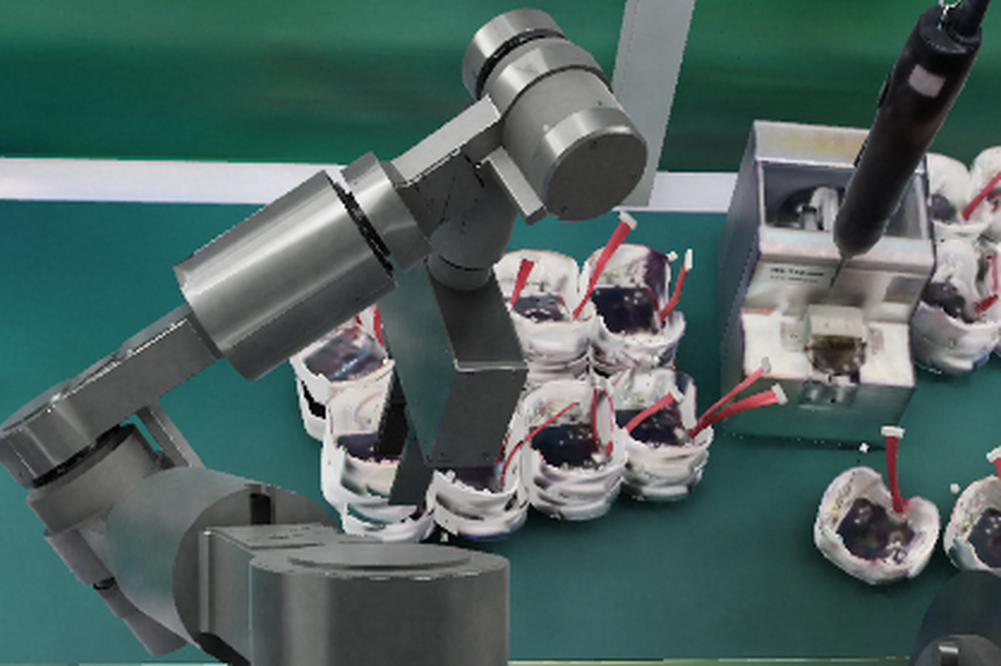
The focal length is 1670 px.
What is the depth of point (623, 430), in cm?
119.1
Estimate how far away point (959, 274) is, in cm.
132.4
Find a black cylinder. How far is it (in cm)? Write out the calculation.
Location: (911, 94)
Edge pixels: (886, 79), (947, 111)
Span in pixels = √((947 − 886)² + (111 − 79)²) = 69 px
Physical span ≈ 4.2 cm
Depth = focal length × physical span ÷ span in pixels = 1670 × 4.2 ÷ 69 = 101.7 cm
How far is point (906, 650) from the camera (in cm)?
120.6
